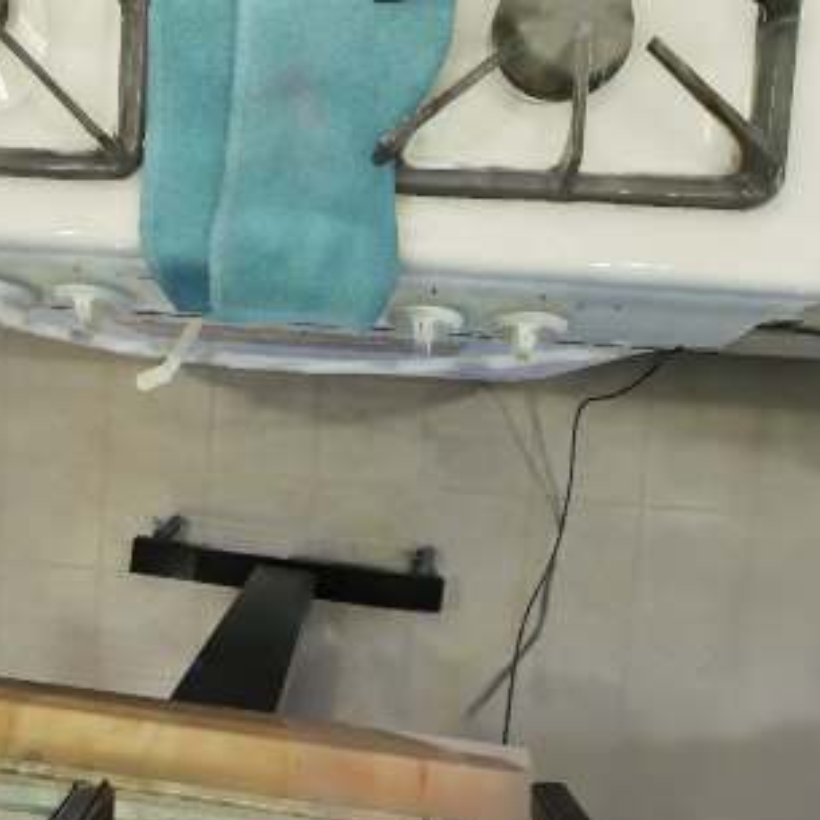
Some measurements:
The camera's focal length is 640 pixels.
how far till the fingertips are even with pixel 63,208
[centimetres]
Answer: 29.2 cm
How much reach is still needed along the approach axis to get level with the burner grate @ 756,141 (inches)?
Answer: 9.1 in
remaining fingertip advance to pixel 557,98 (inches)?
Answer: 10.8 in
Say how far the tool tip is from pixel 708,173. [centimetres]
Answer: 43.5 cm
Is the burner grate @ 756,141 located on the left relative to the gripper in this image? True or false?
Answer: false
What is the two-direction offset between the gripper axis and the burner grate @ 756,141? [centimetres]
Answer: right 24.7 cm and up 24.7 cm
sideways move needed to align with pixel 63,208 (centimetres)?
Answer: left 17.8 cm
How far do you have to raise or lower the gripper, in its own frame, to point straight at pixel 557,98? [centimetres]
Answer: up 29.6 cm
